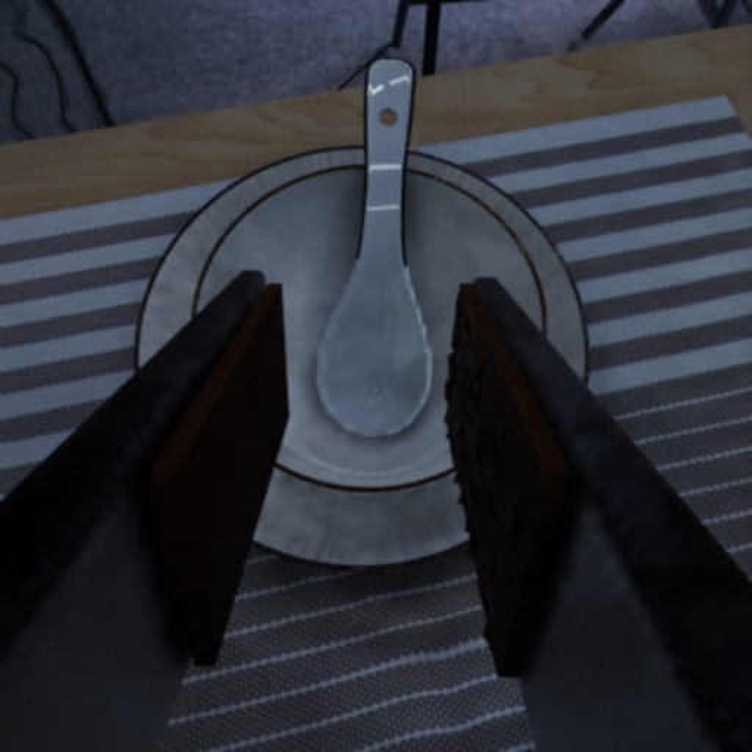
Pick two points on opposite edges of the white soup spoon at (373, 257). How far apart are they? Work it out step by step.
Actual span ≈ 13.4 cm
Endpoints: (373, 60), (373, 439)
Apparent span = 439 - 60 = 379 px
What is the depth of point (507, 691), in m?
0.203
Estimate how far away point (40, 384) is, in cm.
23.9
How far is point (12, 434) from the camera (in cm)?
23.2
